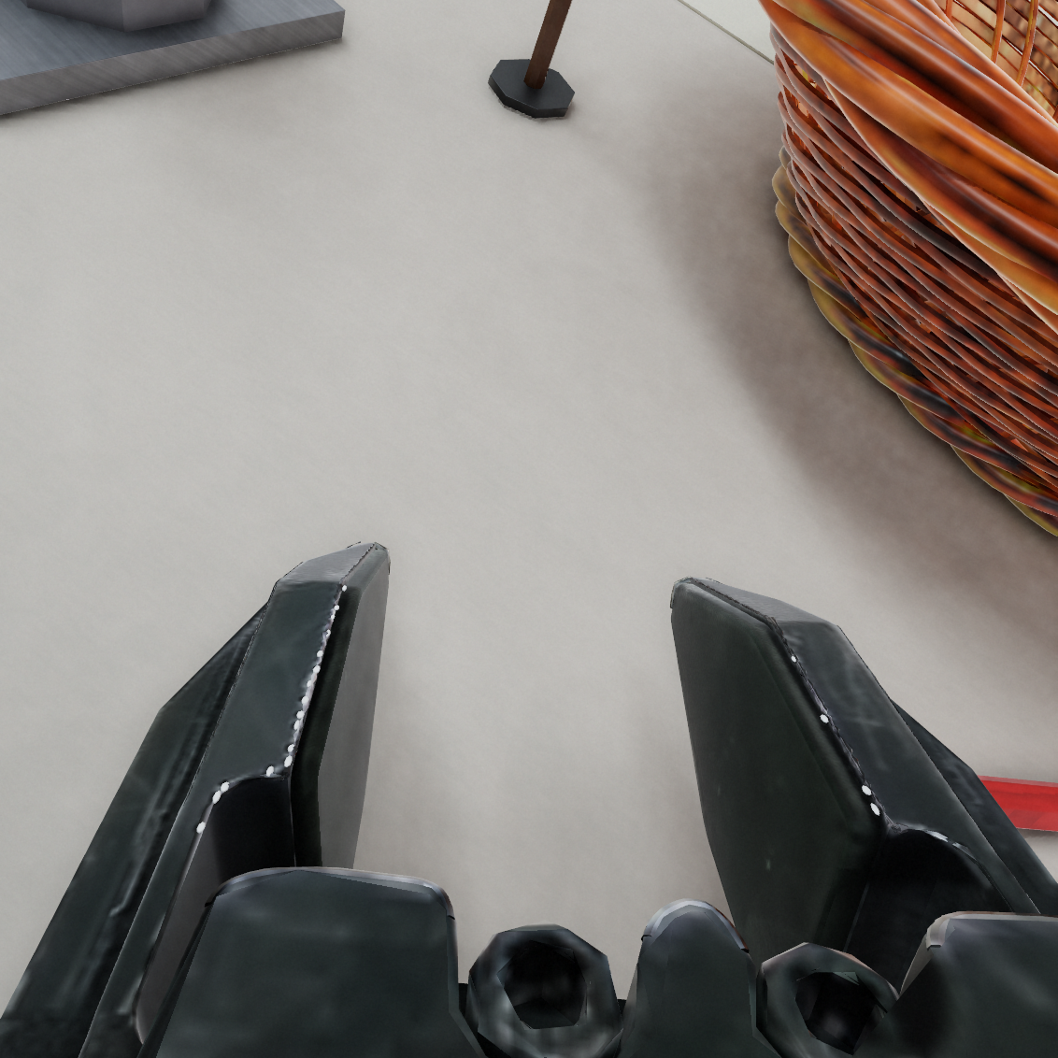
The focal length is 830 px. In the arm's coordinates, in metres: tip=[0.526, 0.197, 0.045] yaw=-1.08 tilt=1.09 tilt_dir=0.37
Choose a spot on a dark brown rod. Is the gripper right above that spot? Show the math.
Dark brown rod: at (520, 89)
Where the gripper would land: (462, 678)
Offset right in the image ~ 0.001 m
Offset up in the image ~ 0.176 m
Image right, in the arm's axes = (cos(yaw), sin(yaw)) = (cos(-1.08), sin(-1.08)) = (0.471, -0.882)
Image up, in the arm's axes = (-sin(yaw), cos(yaw)) = (0.882, 0.471)
Move = offset right * image right + offset up * image up = 0.001 * (0.471, -0.882) + 0.176 * (0.882, 0.471) = (0.156, 0.082) m
New position = tip + move = (0.526, 0.197) + (0.156, 0.082) = (0.682, 0.279) m
Distance to move = sqrt(0.156**2 + 0.082**2) = 0.176 m
Lined up (within 0.02 m)? 0.176 >= 0.02, so no
